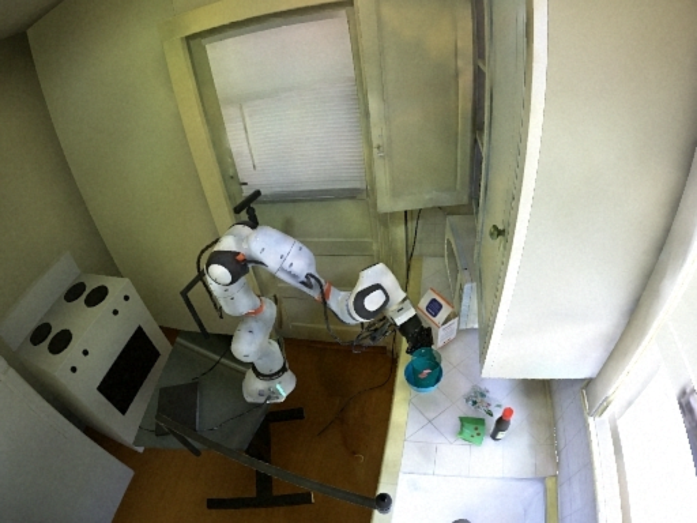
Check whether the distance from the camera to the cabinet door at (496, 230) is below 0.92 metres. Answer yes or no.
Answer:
Yes
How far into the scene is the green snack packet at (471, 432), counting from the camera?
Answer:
1.001 metres
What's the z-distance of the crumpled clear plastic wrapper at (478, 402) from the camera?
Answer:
1.097 metres
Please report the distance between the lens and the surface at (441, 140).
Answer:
1.301 metres
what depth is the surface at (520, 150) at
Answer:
0.503 metres
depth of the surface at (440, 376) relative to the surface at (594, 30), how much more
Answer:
0.700 metres
